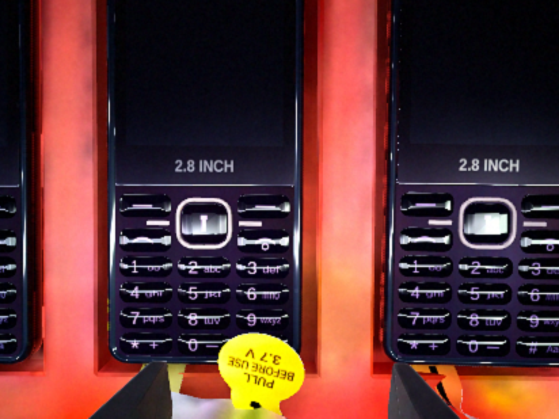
Is pixel (197, 342) within 0.02 m of the gripper's line of approach? Return a boolean.
=> false
Is pixel (21, 229) within 0.037 m of the gripper's line of approach? Return a boolean.
=> false
Is pixel (238, 10) within 0.03 m of the gripper's line of approach? Return a boolean.
=> false
Along the approach vector, what's the offset from the TCP to pixel (197, 342)? Answer in m. Number only.
=> 0.035
What distance separates pixel (21, 229) from the camera? Answer in m. Number only.
=> 0.149
How far in front of the end effector tip, along its axis, is pixel (238, 10)? Answer in m. Number only.
=> 0.073
